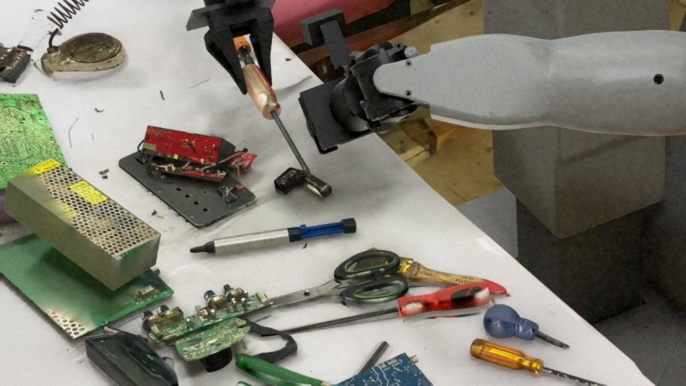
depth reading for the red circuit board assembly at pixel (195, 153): 3.02 m.
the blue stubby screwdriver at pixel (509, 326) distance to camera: 2.76 m.
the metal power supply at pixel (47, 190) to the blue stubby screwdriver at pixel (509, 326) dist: 0.53 m.
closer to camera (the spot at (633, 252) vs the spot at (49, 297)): The spot at (49, 297).
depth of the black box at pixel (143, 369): 2.73 m.
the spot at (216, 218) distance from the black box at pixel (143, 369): 0.29 m.
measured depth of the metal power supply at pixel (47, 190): 2.88 m.
